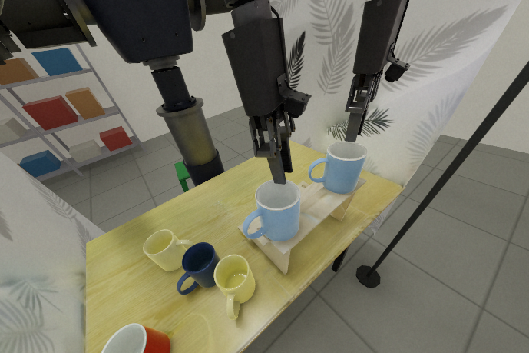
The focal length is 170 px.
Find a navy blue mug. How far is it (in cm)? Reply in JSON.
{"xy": [200, 268], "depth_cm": 48.9}
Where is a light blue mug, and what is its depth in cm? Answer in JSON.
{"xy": [281, 199], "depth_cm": 36.5}
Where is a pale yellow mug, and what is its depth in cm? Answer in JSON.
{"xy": [234, 274], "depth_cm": 46.5}
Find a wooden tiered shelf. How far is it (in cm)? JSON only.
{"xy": [314, 195], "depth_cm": 42.2}
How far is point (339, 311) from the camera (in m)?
0.997
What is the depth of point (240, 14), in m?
0.172
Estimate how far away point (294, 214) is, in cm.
29.9
